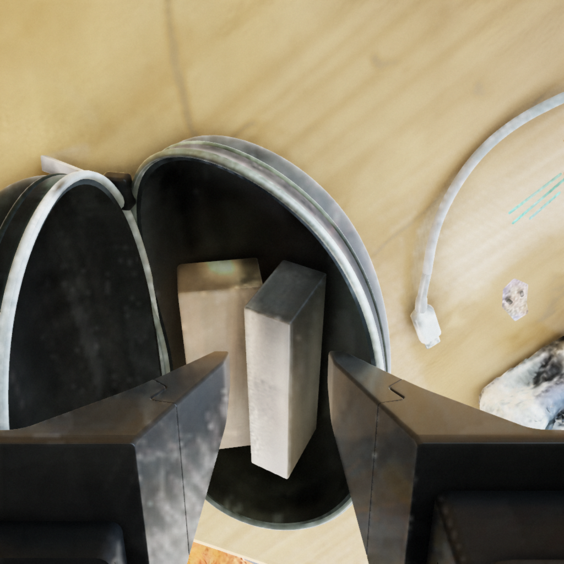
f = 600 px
(1) Figure out whether the rectangular block seen at (297,318) or the white cable seen at (426,322) is nearer the camera.
Solution: The rectangular block
(2) How far is the white cable seen at (426,322) to the rectangular block seen at (297,318)?
Solution: 3.6 inches
(3) Which is the closer of the two, point (142,210) or point (473,383)?
Solution: Point (142,210)
(4) What's the depth to point (109,417)?
Solution: 3.9 inches
(5) Please estimate how far point (412,215) lies from point (329,45).
Solution: 2.8 inches
(6) what depth is point (131,365) at
Solution: 7.6 inches
(7) Is point (329,45) nearer to the point the photo was taken from than point (412,215)? Return a boolean.
Solution: True
(8) 3 inches: is point (249,185) farther than that from the camera? Return a boolean.
Solution: True
